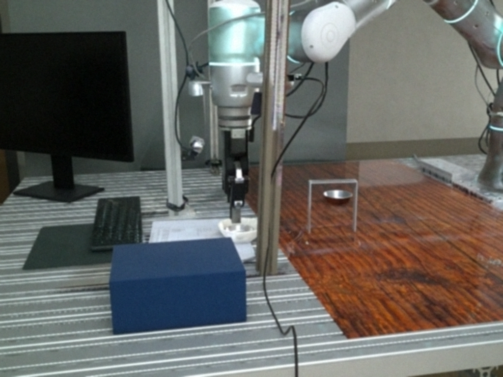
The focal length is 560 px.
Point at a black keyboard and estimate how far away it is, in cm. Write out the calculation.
Pixel: (124, 223)
Opposite edges: (93, 225), (141, 221)
Size in the image = √((141 − 93)² + (225 − 221)²) = 48 px
True size ≈ 10.8 cm
Depth = focal length × true size ÷ size in the image = 560 × 10.8 ÷ 48 = 126.0 cm
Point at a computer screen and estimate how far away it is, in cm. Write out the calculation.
Pixel: (69, 94)
Opposite edges: (65, 32), (68, 202)
Size in the image = √((68 − 65)² + (202 − 32)²) = 170 px
True size ≈ 44.7 cm
Depth = focal length × true size ÷ size in the image = 560 × 44.7 ÷ 170 = 147.2 cm
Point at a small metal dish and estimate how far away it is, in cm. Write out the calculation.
Pixel: (339, 197)
Opposite edges: (325, 197), (350, 197)
Size in the image = 350 − 325 = 25 px
True size ≈ 6.4 cm
Depth = focal length × true size ÷ size in the image = 560 × 6.4 ÷ 25 = 143.4 cm
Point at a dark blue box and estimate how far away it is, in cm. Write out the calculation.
Pixel: (160, 282)
Opposite edges: (109, 290), (246, 279)
Size in the image = √((246 − 109)² + (290 − 279)²) = 137 px
True size ≈ 19.9 cm
Depth = focal length × true size ÷ size in the image = 560 × 19.9 ÷ 137 = 81.3 cm
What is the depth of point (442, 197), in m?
1.527
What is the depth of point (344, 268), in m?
1.063
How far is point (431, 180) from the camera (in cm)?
170.3
